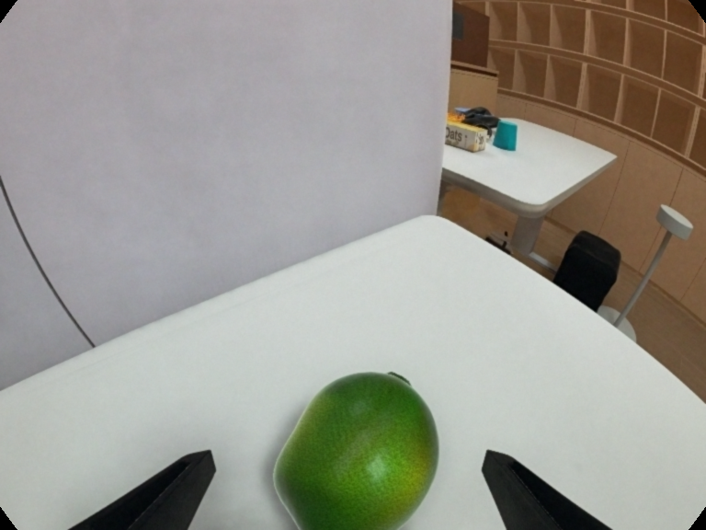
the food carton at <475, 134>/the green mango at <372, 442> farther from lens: food carton
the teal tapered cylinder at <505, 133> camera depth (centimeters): 64.0
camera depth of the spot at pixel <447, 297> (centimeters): 23.8
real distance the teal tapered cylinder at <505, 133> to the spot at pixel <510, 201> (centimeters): 35.6
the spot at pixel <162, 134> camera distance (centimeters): 15.2
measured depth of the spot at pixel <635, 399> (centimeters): 13.6
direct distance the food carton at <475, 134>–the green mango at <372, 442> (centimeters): 66.1
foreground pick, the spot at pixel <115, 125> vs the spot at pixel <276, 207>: spot at pixel <115, 125>
